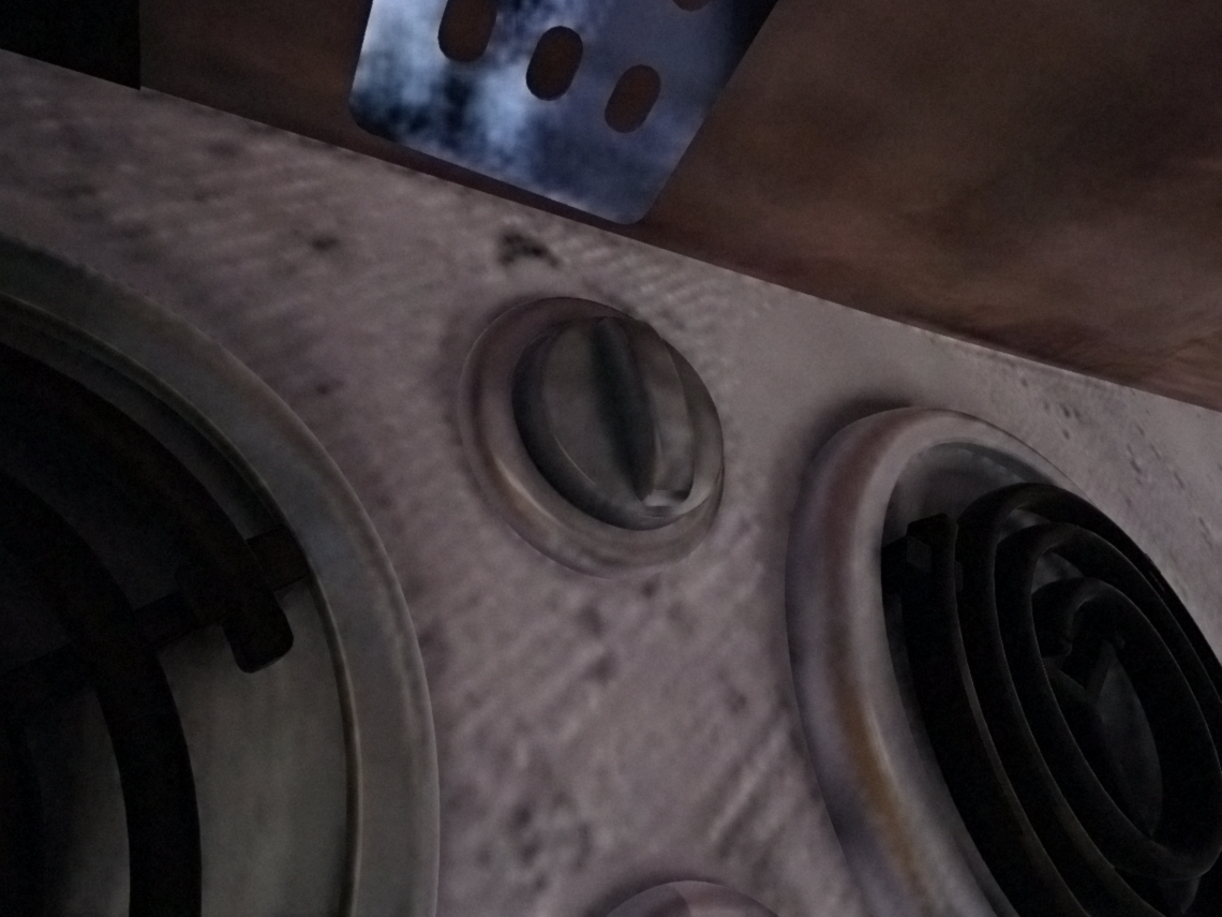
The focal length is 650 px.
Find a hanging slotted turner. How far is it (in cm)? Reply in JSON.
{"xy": [423, 94], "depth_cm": 5.3}
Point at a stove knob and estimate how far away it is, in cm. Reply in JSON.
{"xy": [667, 441], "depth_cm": 9.9}
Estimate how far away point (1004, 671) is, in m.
0.110
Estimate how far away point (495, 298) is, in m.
0.120
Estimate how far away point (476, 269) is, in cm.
12.1
